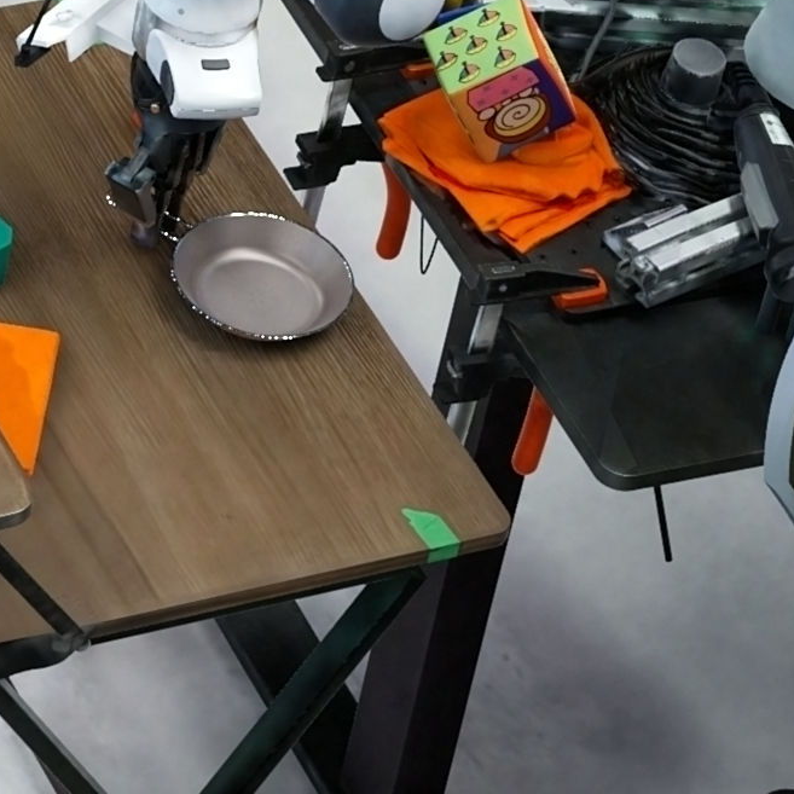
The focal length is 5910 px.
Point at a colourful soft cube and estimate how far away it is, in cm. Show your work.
Location: (520, 96)
Edges: (465, 7), (532, 141)
Size in the image = √((532 − 465)² + (141 − 7)²) = 150 px
Physical size ≈ 11.7 cm
Distance from the camera = focal length × physical size / size in the image = 5910 × 11.7 / 150 = 461.0 cm
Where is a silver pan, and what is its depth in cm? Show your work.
Location: (287, 293)
Edges: (173, 274), (354, 277)
Size in the image = √((354 − 173)² + (277 − 274)²) = 181 px
Physical size ≈ 13.5 cm
Distance from the camera = focal length × physical size / size in the image = 5910 × 13.5 / 181 = 440.8 cm
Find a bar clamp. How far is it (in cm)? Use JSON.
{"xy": [542, 278], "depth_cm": 430.1}
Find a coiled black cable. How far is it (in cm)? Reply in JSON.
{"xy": [626, 86], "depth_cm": 446.4}
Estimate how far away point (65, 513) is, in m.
4.140
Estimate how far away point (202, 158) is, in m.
4.347
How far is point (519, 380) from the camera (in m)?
4.526
